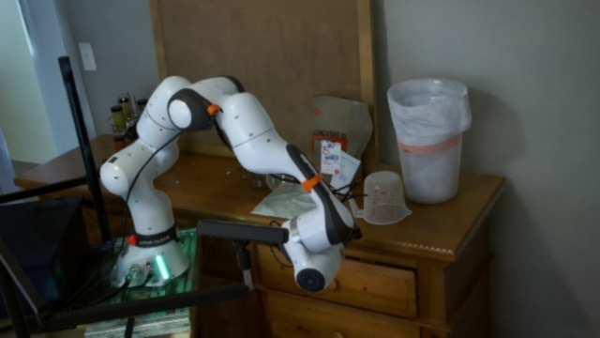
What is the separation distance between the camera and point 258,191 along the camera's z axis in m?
2.349

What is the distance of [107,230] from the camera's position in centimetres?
227.2

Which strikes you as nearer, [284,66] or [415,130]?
[415,130]

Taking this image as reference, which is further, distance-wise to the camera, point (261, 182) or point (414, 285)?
point (261, 182)

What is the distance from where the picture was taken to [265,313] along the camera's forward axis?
7.823ft

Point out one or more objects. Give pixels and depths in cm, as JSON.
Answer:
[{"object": "paper bag", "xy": [356, 126], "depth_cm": 222.4}, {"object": "white paper slip", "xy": [350, 165], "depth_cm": 223.7}, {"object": "plastic bin", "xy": [429, 169], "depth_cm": 205.7}, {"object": "translucent plastic jug", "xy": [375, 211], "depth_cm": 202.4}]

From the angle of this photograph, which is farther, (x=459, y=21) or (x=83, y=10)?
(x=83, y=10)

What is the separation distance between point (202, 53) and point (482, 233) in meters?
1.165

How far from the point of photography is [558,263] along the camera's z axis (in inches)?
89.60

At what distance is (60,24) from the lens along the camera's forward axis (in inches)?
117.69

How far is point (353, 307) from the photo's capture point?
2154 mm

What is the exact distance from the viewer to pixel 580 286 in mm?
2269

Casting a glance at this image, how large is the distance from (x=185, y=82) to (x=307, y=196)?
0.672 m

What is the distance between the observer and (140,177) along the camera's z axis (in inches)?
72.61

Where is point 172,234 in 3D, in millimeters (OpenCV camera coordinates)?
(-355, 182, 1977)

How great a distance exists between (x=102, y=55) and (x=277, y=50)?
3.061ft

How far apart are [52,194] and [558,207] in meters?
1.811

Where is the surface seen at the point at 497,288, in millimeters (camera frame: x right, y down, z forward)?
(677, 410, 2430)
